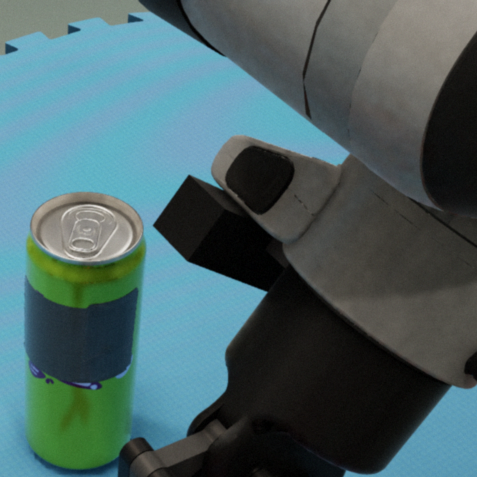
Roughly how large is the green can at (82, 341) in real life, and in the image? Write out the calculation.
Actual size ≈ 14.8 cm
Endpoints: (79, 469), (87, 191)
Apparent size = √((87 − 79)² + (469 − 191)²) = 278 px
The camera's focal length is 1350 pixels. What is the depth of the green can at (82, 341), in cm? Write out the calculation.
Distance from the camera = focal length × actual size / apparent size = 1350 × 14.8 / 278 = 71.9 cm
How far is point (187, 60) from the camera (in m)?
1.05
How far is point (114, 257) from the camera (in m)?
0.62
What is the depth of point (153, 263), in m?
0.85
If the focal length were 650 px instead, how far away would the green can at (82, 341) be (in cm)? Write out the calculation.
Distance from the camera = focal length × actual size / apparent size = 650 × 14.8 / 278 = 34.6 cm
